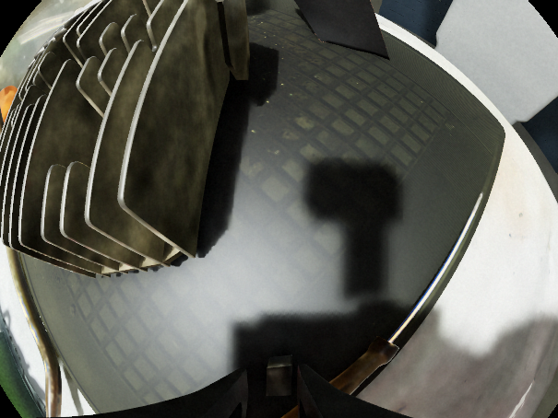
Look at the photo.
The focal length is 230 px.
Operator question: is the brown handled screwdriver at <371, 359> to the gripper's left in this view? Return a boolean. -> False
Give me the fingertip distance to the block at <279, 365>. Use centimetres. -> Around 1.2 centimetres, I'd say.
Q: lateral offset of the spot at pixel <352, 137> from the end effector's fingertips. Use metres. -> Around 0.045 metres right.
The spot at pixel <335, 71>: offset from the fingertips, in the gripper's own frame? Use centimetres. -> You'd move 4.2 centimetres right, 17.4 centimetres up and 6.0 centimetres forward.
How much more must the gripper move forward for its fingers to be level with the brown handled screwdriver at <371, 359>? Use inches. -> Looks like 0.5 inches.
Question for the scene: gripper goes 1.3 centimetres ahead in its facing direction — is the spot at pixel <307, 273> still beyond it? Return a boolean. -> True
